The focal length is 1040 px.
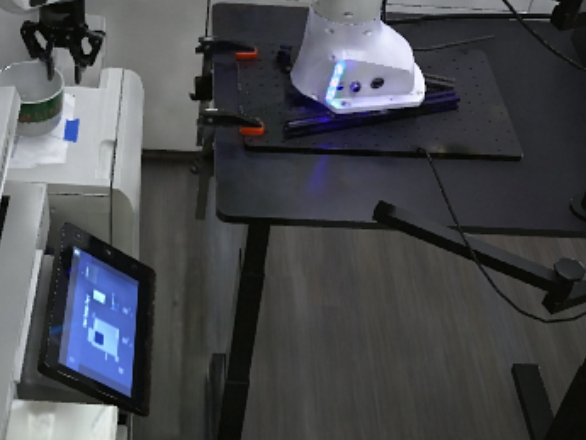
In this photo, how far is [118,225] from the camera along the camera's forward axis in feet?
5.883

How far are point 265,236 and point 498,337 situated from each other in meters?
1.213

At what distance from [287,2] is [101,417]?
5.723 feet

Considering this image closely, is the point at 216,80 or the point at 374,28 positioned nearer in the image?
the point at 374,28

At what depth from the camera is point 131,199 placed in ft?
5.786

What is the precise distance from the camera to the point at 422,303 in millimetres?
2990

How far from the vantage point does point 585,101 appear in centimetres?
187.5

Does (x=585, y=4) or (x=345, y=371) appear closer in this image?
(x=585, y=4)

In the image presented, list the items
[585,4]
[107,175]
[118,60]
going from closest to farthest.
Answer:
[585,4] → [107,175] → [118,60]

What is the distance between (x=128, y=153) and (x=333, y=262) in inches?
52.57

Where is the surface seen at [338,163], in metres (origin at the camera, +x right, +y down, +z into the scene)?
(0.072, -0.089, 1.662)

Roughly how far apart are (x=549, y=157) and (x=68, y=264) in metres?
0.802

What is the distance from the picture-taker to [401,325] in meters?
2.920

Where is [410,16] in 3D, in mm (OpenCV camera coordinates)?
(225, -392, 2020)

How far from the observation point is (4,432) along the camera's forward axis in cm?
135.4

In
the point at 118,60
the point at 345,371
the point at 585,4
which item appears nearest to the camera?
the point at 585,4

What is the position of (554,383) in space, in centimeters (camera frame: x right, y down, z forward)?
(69.8, 43.6, 283.6)

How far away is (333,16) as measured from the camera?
5.264 feet

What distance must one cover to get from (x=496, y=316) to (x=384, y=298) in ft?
1.045

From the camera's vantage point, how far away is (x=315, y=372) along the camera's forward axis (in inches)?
108.76

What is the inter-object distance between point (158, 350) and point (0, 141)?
4.557 ft

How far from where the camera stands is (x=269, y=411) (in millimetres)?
2654
